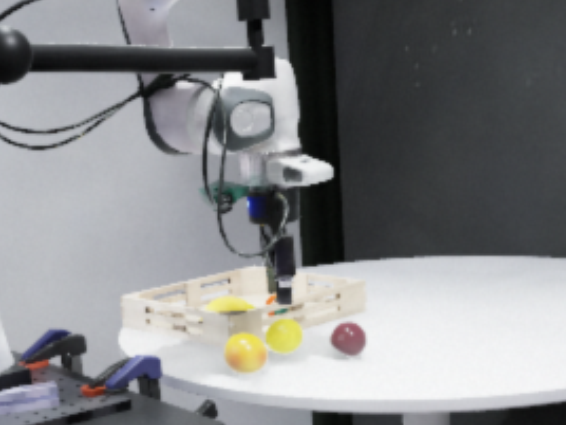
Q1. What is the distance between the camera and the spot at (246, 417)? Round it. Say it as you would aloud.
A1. three hundred six centimetres

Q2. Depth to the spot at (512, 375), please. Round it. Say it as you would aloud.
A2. one hundred sixty-five centimetres

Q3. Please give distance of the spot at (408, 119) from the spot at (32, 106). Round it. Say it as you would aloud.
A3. eighty-seven centimetres

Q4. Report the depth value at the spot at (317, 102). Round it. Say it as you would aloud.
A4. three hundred fourteen centimetres

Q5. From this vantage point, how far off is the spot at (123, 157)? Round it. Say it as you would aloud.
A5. two hundred eighty centimetres

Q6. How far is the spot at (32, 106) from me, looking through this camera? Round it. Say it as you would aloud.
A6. two hundred sixty-five centimetres

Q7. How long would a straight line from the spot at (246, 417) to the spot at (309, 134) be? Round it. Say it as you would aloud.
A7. seventy-two centimetres

